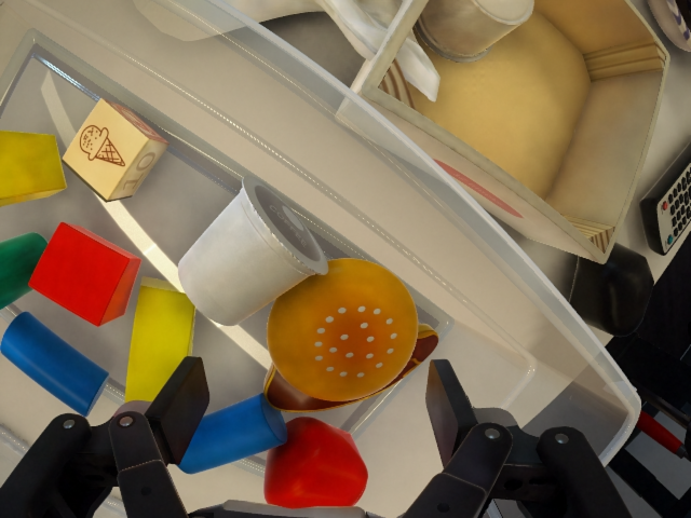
<question>How far is the white cup located at (253, 263) from where the picture was taken?
1: 122 mm
2: 70 mm</question>
<answer>1</answer>
<question>Estimate the camera's range to the blue cylinder located at (246, 417).
1: 96 mm
2: 158 mm</question>
<answer>2</answer>
<question>depth check: the surface at (499, 479) vs the red block located at (84, 278), which is farther
1: the red block located at (84, 278)
2: the surface at (499, 479)</question>
<answer>1</answer>
<question>What's the distance to the ice cream picture cube located at (110, 154) from the camera position?
1: 115 mm
2: 179 mm</question>
<answer>1</answer>
<question>What's the depth of the orange toy bun located at (315, 336) in this frame?
1: 37 mm
2: 59 mm
3: 146 mm
4: 93 mm</question>
<answer>3</answer>
<question>If you measured from the camera, would the surface at (439, 91) or the surface at (71, 269) be closer?
1: the surface at (439, 91)
2: the surface at (71, 269)</question>
<answer>2</answer>
